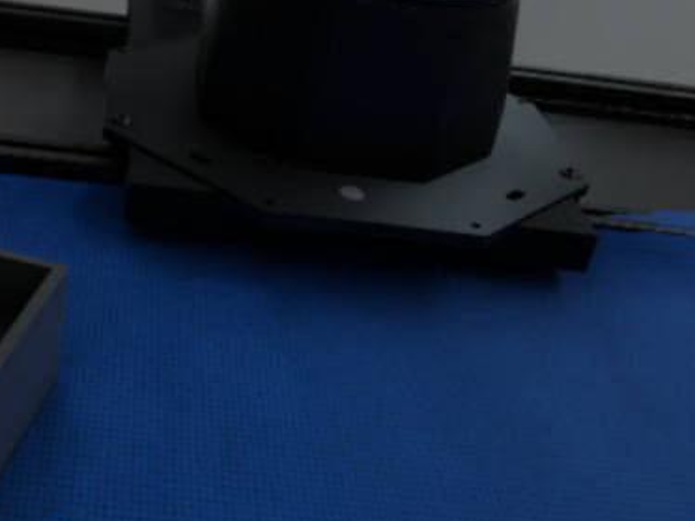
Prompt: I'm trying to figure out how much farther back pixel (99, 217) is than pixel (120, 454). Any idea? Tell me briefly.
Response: Relative to pixel (120, 454), pixel (99, 217) is further back by 11.3 cm.

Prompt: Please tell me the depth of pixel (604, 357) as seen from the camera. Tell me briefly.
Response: The z-distance from the camera to pixel (604, 357) is 46.9 cm.

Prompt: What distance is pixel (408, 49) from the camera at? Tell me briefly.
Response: Relative to the camera, pixel (408, 49) sits at a depth of 46.4 cm.

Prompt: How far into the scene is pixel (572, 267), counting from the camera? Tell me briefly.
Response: The estimated depth of pixel (572, 267) from the camera is 49.7 cm.

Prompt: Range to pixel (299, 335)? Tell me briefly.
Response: The z-distance from the camera to pixel (299, 335) is 43.8 cm.

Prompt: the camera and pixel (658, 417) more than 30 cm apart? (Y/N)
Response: Y.

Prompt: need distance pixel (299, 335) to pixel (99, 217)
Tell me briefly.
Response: Going straight from pixel (299, 335) to pixel (99, 217) covers 9.6 cm.

